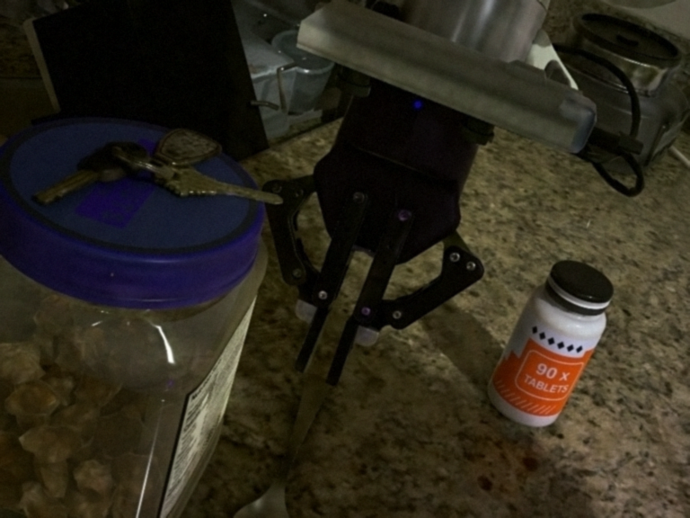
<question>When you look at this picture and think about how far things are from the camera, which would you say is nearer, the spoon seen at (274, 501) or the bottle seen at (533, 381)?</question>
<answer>The spoon</answer>
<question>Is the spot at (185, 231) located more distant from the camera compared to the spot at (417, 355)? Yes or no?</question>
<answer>No</answer>
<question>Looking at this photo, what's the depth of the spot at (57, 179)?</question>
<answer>~380 millimeters</answer>
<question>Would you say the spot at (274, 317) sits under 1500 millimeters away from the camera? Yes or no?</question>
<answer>Yes</answer>
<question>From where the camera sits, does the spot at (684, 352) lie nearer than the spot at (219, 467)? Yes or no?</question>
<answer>No</answer>
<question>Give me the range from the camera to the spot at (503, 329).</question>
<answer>~700 millimeters</answer>
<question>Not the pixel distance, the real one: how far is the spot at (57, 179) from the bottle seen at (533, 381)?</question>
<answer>~335 millimeters</answer>
